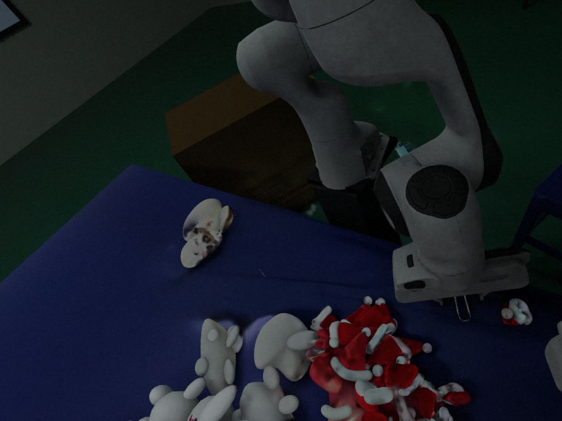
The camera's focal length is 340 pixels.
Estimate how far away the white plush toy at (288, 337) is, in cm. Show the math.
Actual size ≈ 10.0 cm
Opposite edges: (277, 367), (296, 317)
Apparent size = √((296 - 277)² + (367 - 317)²) = 53 px
Depth = focal length × actual size / apparent size = 340 × 10.0 / 53 = 64.2 cm
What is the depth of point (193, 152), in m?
1.48
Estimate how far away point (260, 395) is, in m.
0.54
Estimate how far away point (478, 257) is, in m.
0.44
